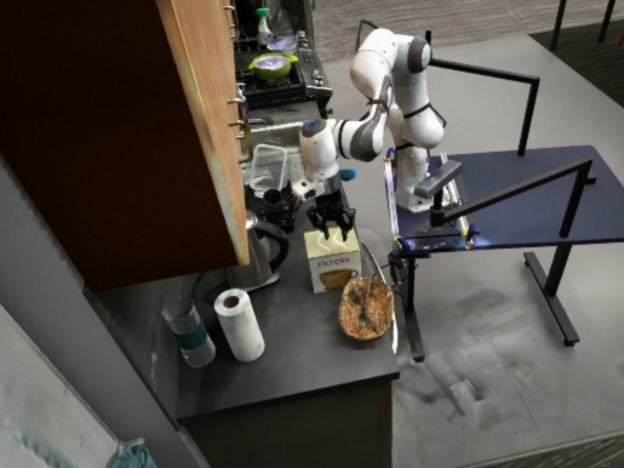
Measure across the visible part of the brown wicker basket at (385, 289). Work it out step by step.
True span ≈ 16.1 cm
Edges: (340, 303), (392, 315)
Apparent span = √((392 − 340)² + (315 − 303)²) = 53 px
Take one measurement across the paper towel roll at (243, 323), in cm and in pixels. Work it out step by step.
True span ≈ 8.7 cm
Edges: (224, 331), (255, 319)
Apparent span = √((255 − 224)² + (331 − 319)²) = 33 px
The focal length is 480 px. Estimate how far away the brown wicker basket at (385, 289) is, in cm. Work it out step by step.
Depth = focal length × true span / apparent span = 480 × 16.1 / 53 = 145.8 cm
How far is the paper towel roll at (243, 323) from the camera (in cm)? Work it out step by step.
Depth = focal length × true span / apparent span = 480 × 8.7 / 33 = 126.5 cm
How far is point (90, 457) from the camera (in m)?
1.10
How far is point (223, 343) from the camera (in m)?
1.43
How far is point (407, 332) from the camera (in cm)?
244.9
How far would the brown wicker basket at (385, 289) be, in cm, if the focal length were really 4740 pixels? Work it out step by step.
Depth = focal length × true span / apparent span = 4740 × 16.1 / 53 = 1439.9 cm
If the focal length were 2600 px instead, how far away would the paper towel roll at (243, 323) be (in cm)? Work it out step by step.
Depth = focal length × true span / apparent span = 2600 × 8.7 / 33 = 685.5 cm
